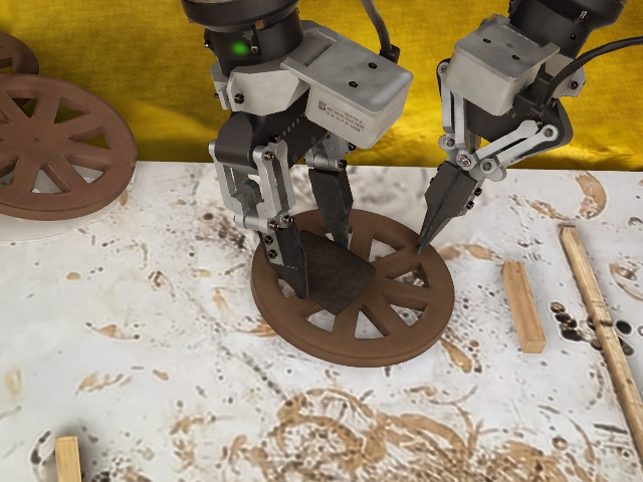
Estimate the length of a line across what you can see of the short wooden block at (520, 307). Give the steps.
Physical span ≈ 1.6 cm
Edge pixels: (511, 310), (535, 303)
Span in pixels = sqrt((535 - 511)^2 + (310 - 303)^2) = 25 px
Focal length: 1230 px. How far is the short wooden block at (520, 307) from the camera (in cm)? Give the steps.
Distance = focal length * physical span / span in pixels = 1230 * 1.6 / 25 = 78.7 cm
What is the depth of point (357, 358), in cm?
72.8
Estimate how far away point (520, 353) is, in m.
0.763
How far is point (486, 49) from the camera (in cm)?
69.9
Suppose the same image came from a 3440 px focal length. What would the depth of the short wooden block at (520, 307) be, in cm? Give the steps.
Distance = focal length * physical span / span in pixels = 3440 * 1.6 / 25 = 220.2 cm
